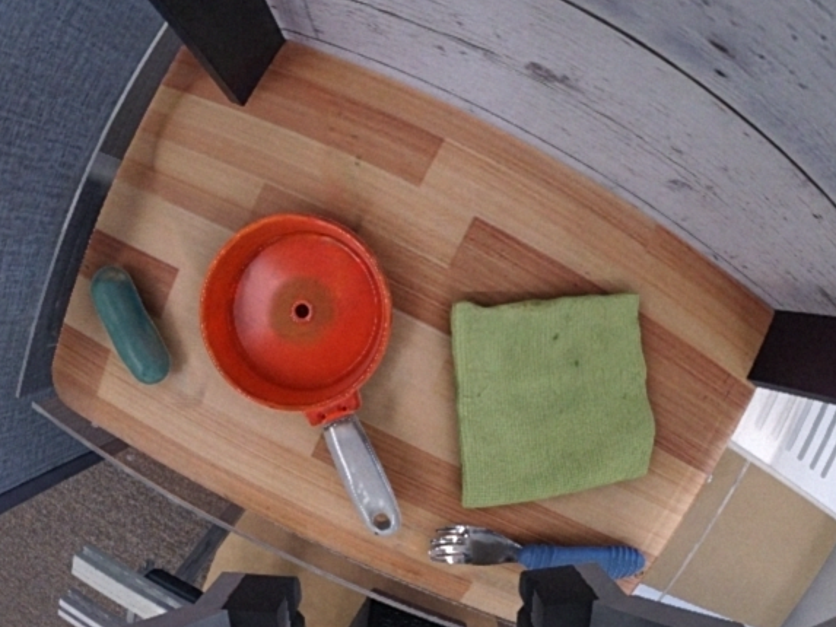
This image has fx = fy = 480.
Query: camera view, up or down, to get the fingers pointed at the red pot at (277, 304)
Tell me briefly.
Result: Shift up, then it points at the red pot at (277, 304).
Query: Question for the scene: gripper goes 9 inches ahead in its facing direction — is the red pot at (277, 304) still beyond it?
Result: no
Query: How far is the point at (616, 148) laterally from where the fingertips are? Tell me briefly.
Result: 3 inches to the right or so.
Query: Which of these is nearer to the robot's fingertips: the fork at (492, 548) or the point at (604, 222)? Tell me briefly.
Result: The answer is the fork at (492, 548).
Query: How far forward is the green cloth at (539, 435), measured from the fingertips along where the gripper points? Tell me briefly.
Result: Approx. 6 inches.
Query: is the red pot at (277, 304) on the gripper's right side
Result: no
